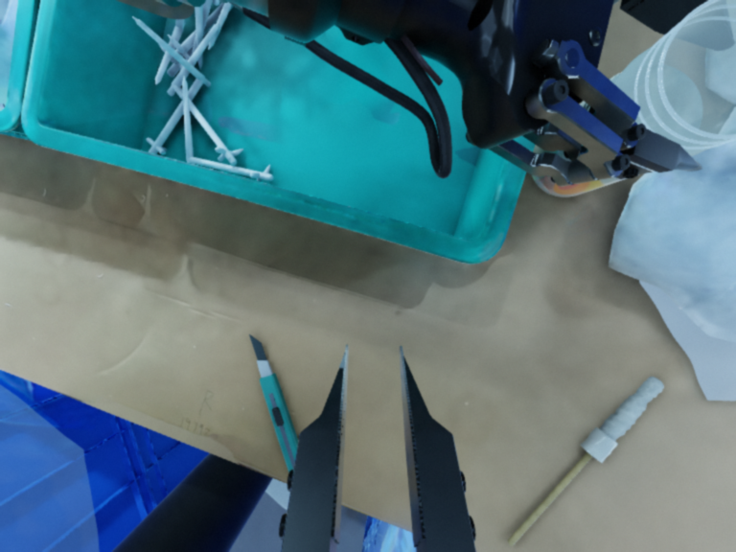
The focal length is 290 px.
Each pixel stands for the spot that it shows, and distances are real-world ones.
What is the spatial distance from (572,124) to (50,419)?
1019 millimetres

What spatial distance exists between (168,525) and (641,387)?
56.1cm

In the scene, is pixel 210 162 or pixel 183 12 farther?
pixel 210 162

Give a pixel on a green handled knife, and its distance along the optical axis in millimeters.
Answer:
(278, 415), 270 millimeters

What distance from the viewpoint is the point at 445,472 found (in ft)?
0.247

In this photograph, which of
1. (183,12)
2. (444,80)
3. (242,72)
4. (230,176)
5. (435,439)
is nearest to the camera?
(435,439)

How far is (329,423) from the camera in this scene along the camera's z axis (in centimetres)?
8.5

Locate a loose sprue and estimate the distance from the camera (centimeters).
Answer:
(192, 69), 24.2 centimeters

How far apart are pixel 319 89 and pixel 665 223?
27.3cm

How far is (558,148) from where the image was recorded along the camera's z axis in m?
0.131

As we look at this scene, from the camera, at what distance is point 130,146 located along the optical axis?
0.269 meters

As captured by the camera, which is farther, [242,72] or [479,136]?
[242,72]

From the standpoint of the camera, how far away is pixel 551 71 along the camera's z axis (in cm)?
9.2

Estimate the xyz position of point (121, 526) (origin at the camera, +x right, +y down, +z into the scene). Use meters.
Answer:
(-0.609, 0.618, 0.712)

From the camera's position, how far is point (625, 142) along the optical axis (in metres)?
0.111

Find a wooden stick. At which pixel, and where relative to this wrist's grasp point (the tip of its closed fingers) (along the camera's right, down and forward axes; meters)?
(621, 423), offset (0.200, 0.089, 0.116)

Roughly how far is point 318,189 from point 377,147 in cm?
6.3

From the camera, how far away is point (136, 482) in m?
0.757

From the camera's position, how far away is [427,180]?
247 millimetres

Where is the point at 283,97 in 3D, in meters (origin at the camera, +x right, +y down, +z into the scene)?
(-0.076, -0.160, 0.258)
